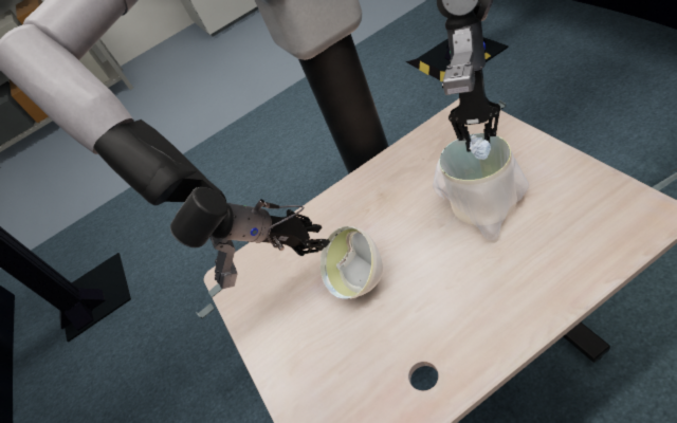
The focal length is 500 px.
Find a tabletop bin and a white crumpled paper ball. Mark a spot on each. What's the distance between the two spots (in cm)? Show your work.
Tabletop bin: at (501, 183), depth ≈ 90.5 cm
White crumpled paper ball: at (478, 145), depth ≈ 91.8 cm
Gap in the image plane ≈ 8.1 cm
Depth gap = 91.8 - 90.5 = 1.3 cm
Straight-line distance = sqrt(gap in the image plane^2 + depth gap^2) = sqrt(8.1^2 + 1.3^2) = 8.2 cm
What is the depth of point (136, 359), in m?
1.824
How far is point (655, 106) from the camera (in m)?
1.821
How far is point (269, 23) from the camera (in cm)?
103.9
